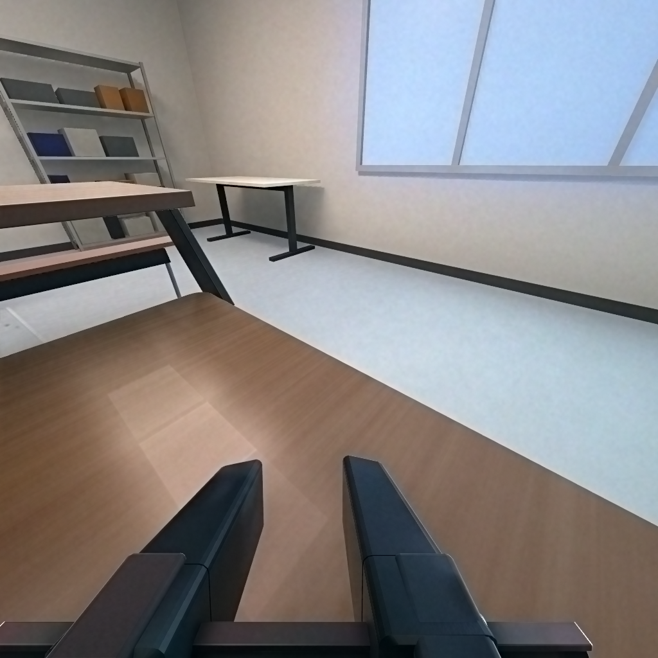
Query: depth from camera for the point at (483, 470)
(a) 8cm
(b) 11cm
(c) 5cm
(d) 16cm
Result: d
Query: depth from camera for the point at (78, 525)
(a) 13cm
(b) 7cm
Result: a
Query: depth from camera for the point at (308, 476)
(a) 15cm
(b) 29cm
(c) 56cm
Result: a
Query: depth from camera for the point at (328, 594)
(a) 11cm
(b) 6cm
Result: a
